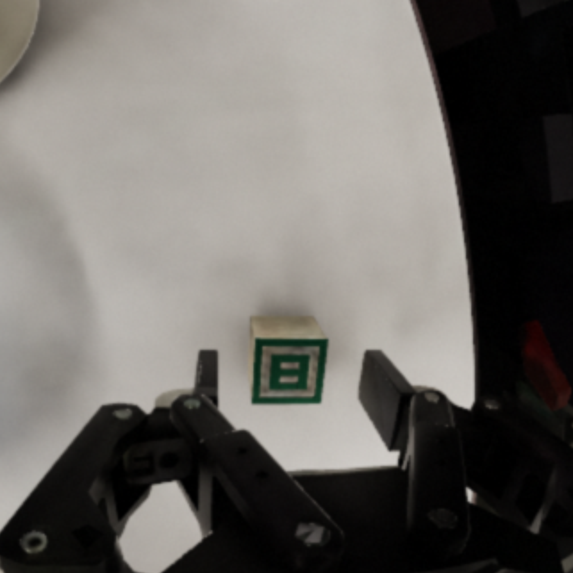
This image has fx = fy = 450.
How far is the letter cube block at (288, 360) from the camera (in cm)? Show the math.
Actual span ≈ 3.7 cm
Opposite edges: (288, 316), (288, 405)
Apparent span = 405 − 316 = 89 px
Depth = focal length × actual span / apparent span = 450 × 3.7 / 89 = 18.7 cm
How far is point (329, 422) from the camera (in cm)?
21.3
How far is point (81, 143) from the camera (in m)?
0.170
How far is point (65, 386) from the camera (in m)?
0.204
